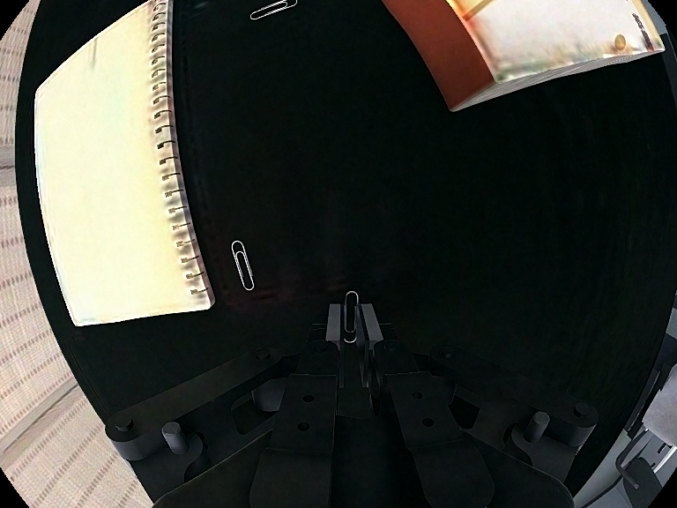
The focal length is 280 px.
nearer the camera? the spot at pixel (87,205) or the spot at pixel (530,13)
The spot at pixel (530,13).
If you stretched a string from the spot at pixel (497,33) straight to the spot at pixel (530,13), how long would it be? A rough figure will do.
3cm.
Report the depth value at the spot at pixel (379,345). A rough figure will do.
9cm.
